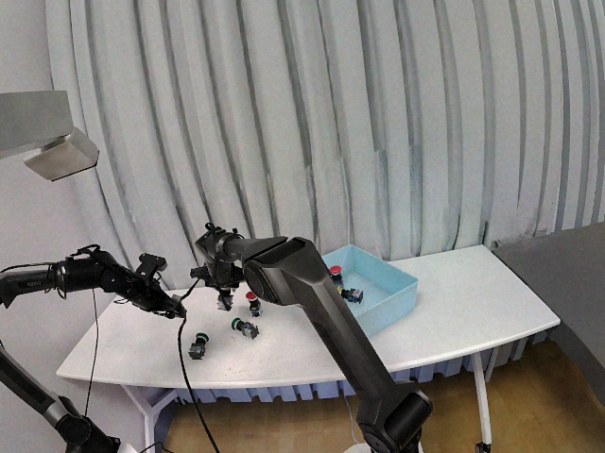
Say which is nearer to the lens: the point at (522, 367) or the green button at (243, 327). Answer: the green button at (243, 327)
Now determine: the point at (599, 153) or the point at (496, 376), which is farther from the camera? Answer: the point at (496, 376)
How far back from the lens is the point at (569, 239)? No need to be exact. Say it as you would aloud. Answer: ninety-four centimetres
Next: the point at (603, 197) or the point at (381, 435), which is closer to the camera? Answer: the point at (381, 435)
